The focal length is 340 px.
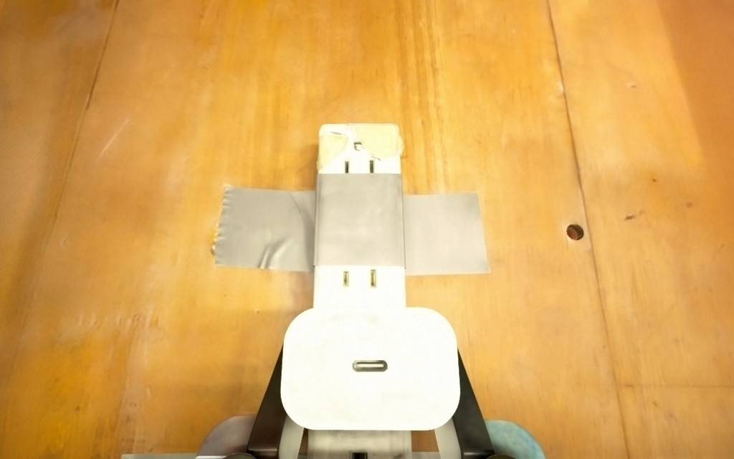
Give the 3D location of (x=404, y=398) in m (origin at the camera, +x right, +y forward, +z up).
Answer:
(0.009, 0.078, -0.039)

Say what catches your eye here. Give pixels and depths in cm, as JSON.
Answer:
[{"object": "duct tape", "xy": [372, 229], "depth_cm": 16.2}, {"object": "white usb charger block", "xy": [356, 371], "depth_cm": 8.0}, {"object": "white power strip", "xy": [340, 143], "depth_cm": 17.5}]

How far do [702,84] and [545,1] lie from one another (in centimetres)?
11.5

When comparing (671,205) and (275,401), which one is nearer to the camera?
(275,401)

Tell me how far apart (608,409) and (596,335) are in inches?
1.36

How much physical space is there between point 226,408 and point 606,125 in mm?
270

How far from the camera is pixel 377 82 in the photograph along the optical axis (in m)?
0.219

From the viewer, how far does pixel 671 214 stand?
19.3 cm

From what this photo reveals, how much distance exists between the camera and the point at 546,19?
233mm

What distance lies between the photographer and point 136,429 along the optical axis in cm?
16.3

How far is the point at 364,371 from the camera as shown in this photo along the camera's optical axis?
0.080 meters

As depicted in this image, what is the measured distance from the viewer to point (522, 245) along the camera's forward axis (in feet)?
0.618

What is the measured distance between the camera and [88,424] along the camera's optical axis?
6.44 inches

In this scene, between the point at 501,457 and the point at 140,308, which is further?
the point at 140,308

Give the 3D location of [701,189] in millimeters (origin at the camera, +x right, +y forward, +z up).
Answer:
(196, 197, 23)

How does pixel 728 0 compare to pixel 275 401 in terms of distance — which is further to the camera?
pixel 728 0

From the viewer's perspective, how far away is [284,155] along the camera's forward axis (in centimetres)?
20.4

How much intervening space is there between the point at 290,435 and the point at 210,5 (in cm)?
27.5
